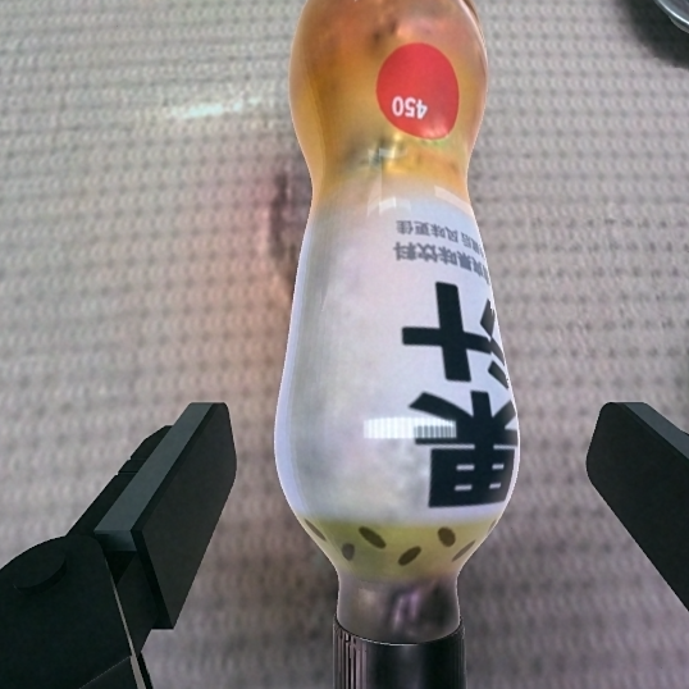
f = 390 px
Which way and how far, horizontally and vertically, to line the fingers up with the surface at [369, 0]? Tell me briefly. Just 1.0 cm to the left and 9.7 cm up.
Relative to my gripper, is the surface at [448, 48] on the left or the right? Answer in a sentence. It's right for the surface at [448, 48].
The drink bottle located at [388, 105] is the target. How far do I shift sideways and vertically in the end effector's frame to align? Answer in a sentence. To line the gripper up with the drink bottle located at [388, 105] in its own frame, it should move 0.5 cm to the left and 7.2 cm up.
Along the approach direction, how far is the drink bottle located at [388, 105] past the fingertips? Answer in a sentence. The drink bottle located at [388, 105] is 4.0 cm ahead.
